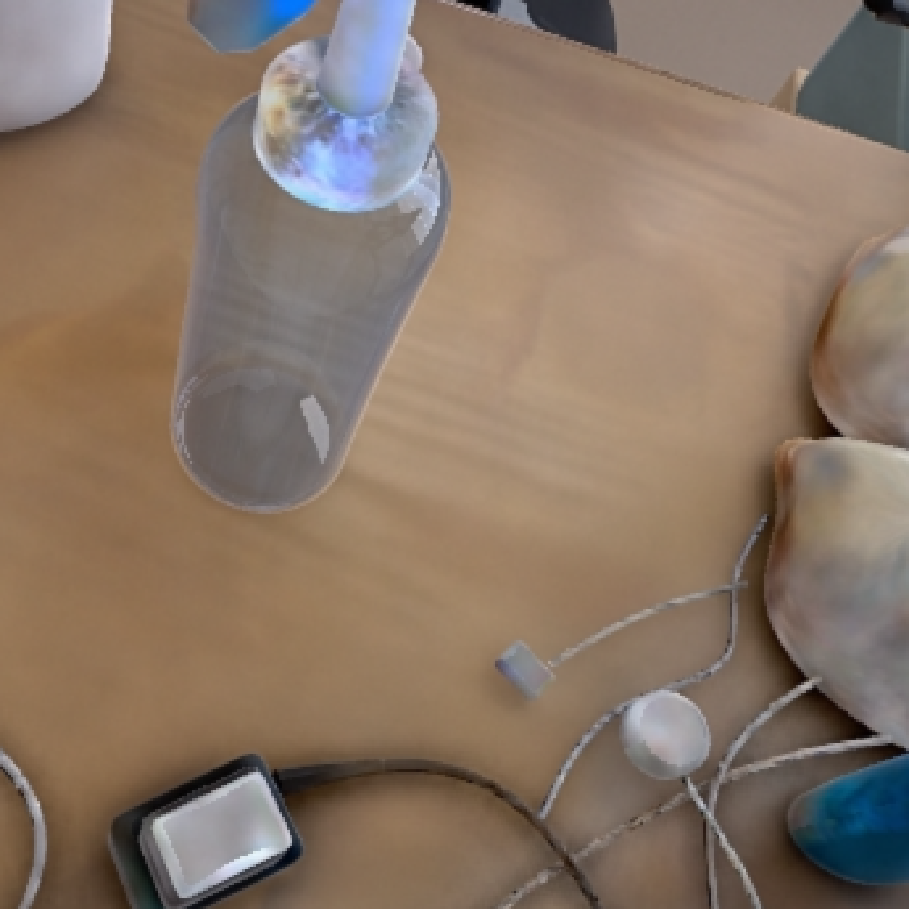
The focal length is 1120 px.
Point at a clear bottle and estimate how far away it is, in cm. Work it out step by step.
Pixel: (288, 375)
Edge pixels: (190, 282), (397, 342)
Size in pixels = sqrt((397 - 190)^2 + (342 - 282)^2) = 216 px
Physical size ≈ 6.1 cm
Depth = focal length * physical size / size in pixels = 1120 * 6.1 / 216 = 31.6 cm
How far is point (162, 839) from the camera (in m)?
0.287
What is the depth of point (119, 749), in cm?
34.9
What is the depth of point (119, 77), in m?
0.483
